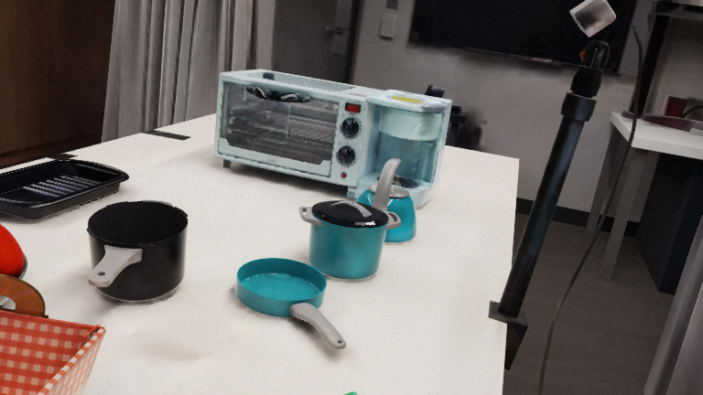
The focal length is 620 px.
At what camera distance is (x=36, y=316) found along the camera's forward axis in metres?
0.489

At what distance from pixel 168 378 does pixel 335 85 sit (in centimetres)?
86.3

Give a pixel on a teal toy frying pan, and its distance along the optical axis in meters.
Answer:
[286, 293], 0.791 meters

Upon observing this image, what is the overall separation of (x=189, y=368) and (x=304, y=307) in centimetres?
15.5

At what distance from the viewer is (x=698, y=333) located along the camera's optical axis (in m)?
1.593

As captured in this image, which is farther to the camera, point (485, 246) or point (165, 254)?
point (485, 246)

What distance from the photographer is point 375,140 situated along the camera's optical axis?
4.160 ft

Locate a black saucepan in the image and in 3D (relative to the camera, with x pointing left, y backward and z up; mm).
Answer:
(143,234), at (270, -801, -48)

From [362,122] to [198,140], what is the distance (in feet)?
1.755

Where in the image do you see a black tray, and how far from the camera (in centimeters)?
(58, 184), 107.1 centimeters

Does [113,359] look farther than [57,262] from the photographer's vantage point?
No

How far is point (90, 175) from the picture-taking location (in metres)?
1.112

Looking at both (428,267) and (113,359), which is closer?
(113,359)

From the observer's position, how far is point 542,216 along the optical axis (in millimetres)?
770

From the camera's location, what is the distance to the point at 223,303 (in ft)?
2.473

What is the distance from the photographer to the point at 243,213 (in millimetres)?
1068

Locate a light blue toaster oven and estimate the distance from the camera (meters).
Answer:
(279,107), 1.216 meters

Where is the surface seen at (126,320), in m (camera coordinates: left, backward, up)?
(0.249, -0.685, -0.137)

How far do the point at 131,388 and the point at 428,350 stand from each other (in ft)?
1.067

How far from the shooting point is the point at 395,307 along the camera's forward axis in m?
0.806

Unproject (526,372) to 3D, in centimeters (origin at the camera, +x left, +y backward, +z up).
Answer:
(-60.8, -214.1, -60.8)

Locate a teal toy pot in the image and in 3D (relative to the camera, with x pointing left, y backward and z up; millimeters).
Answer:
(331, 240), at (27, -842, -58)
